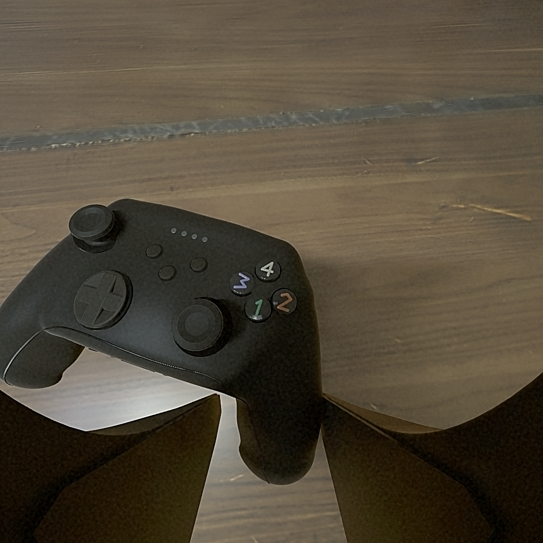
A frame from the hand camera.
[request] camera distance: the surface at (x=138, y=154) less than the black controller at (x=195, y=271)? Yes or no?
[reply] No.
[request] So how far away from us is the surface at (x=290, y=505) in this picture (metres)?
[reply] The depth is 0.165 m.
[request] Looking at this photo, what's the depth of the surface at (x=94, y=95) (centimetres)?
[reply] Estimated at 27.5 cm.
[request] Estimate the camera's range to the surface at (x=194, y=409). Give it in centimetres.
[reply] Roughly 8.2 cm from the viewpoint.
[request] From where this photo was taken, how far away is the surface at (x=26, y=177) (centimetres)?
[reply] Looks like 24.0 cm.
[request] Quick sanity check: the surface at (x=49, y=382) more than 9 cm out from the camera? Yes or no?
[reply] Yes.
